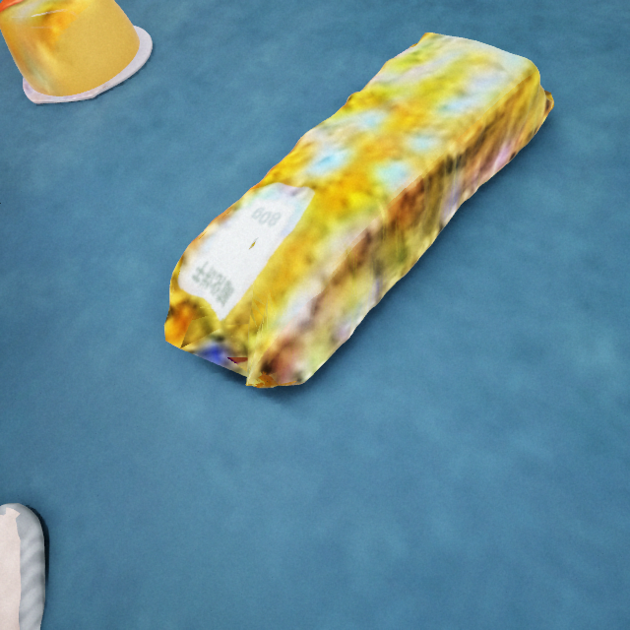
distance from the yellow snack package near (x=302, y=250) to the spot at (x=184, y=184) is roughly 106 millimetres
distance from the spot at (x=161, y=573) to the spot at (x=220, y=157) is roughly 182 millimetres
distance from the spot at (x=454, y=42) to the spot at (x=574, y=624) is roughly 194 millimetres
